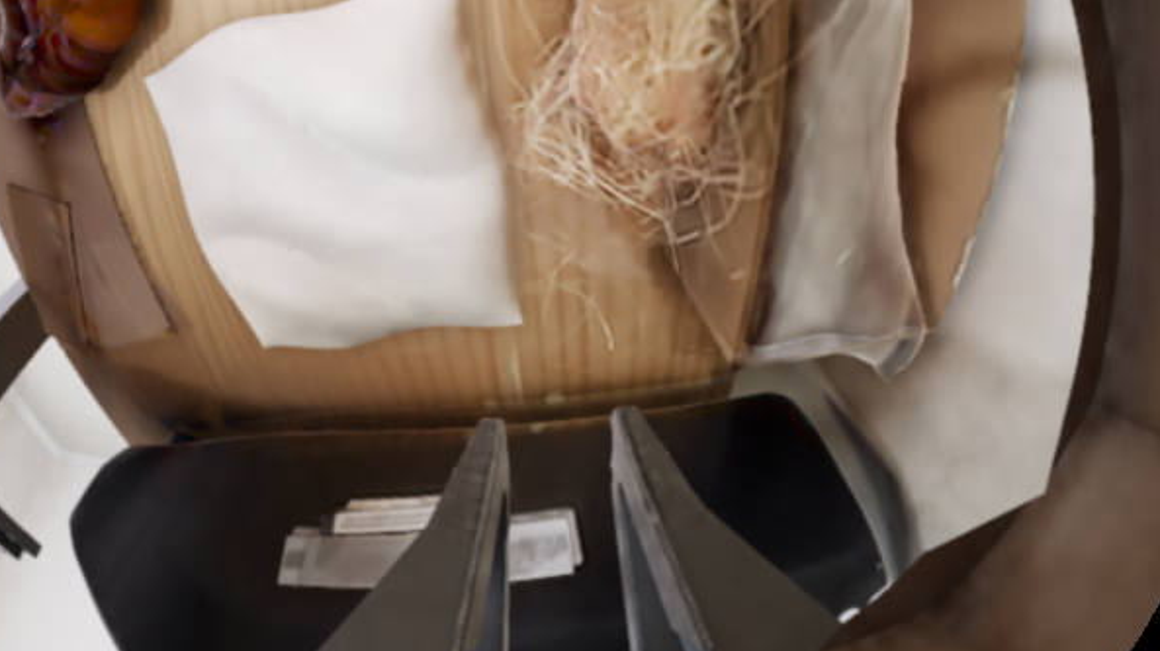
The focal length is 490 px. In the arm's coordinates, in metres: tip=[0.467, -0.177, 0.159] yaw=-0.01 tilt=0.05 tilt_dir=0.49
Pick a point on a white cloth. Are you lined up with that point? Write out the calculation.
White cloth: at (278, 173)
Going straight down, the gripper lands at: (530, 218)
Error right in the picture ≈ -0.091 m
Error up in the picture ≈ 0.032 m
Picture right, in the arm's axes = (cos(yaw), sin(yaw)) = (cos(-0.01), sin(-0.01)) = (1.000, -0.010)
Picture up, in the arm's axes = (-sin(yaw), cos(yaw)) = (0.010, 1.000)
Move = error right · picture right + error up · picture up = -0.091 · (1.000, -0.010) + 0.032 · (0.010, 1.000) = (-0.091, 0.033) m
Target = tip + move = (0.467, -0.177) + (-0.091, 0.033) = (0.376, -0.144) m
Distance to move = √((-0.091)² + 0.033²) = 0.097 m
Lined up (within 0.02 m)? 0.097 ≥ 0.02, so no
